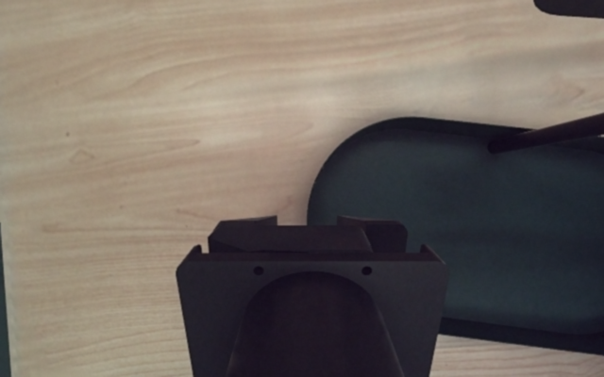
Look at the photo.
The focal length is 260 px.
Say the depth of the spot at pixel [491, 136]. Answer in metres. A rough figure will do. 0.21
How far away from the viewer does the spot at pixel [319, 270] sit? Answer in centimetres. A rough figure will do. 10
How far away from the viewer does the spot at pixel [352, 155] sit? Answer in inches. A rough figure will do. 9
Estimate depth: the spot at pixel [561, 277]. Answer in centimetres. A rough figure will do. 21
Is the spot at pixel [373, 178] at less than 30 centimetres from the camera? yes
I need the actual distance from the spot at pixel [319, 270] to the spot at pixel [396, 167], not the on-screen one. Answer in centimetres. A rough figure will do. 15
